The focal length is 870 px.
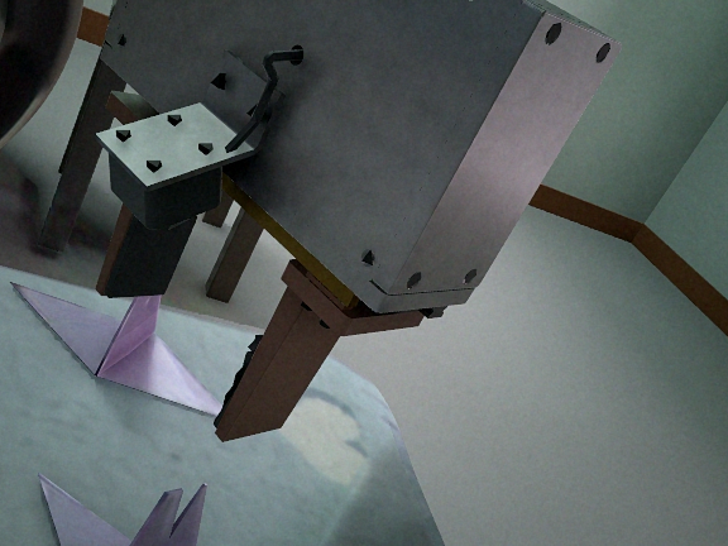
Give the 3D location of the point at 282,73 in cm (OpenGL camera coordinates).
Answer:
(-2.2, 5.4, -23.7)

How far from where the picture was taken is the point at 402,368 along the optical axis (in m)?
1.683

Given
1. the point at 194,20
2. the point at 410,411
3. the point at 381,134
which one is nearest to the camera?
the point at 381,134

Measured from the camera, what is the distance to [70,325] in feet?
1.538

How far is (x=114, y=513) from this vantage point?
0.374 metres

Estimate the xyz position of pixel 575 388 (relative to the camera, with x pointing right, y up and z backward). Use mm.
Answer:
(483, -264, -1983)

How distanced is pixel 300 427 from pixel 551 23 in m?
0.339

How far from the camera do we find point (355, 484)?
0.470 m

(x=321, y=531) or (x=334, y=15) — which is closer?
(x=334, y=15)

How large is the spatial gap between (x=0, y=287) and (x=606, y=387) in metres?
1.797

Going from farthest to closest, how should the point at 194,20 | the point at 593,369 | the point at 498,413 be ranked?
the point at 593,369, the point at 498,413, the point at 194,20

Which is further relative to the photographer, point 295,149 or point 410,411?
point 410,411

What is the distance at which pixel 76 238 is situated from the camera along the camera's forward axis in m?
1.534

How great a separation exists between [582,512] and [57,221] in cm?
103.4

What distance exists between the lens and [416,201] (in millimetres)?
210

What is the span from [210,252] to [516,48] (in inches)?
61.81

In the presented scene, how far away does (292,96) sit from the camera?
0.770 feet

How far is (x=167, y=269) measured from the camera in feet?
1.046

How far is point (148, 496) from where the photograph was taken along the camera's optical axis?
1.286 feet

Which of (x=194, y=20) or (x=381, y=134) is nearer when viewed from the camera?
(x=381, y=134)

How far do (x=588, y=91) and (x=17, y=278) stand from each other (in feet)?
1.207

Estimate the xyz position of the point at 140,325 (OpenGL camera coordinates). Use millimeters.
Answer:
(-121, -28, -469)

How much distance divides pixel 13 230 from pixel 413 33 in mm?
1390
